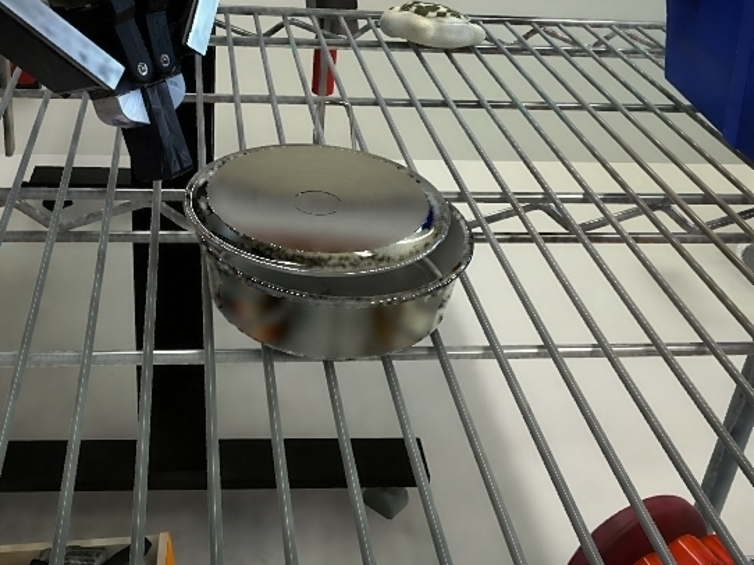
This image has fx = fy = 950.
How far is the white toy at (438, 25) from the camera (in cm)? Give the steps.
Physical span ≈ 7.0 cm
Opposite edges: (381, 16), (485, 33)
Apparent span = √((485 - 381)² + (33 - 16)²) = 105 px
Depth = focal length · physical span / apparent span = 950 · 7.0 / 105 = 63.3 cm
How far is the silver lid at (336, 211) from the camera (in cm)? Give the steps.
Physical span ≈ 9.7 cm
Opposite edges: (183, 198), (450, 222)
Apparent span = √((450 - 183)² + (222 - 198)²) = 268 px
Depth = focal length · physical span / apparent span = 950 · 9.7 / 268 = 34.4 cm
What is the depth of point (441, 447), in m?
1.320
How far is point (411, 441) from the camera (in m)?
0.286
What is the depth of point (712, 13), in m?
0.512
